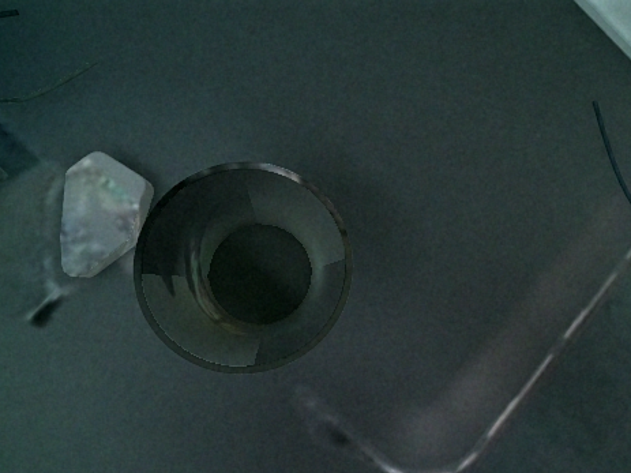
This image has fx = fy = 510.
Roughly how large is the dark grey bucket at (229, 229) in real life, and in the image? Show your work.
Actual span ≈ 17.7 cm
Edge pixels: (166, 344), (320, 190)
Apparent span = √((320 - 166)² + (344 - 190)²) = 218 px
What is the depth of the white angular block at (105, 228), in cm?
59.2
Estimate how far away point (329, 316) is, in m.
0.440
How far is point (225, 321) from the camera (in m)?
0.586
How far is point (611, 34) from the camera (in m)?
0.751
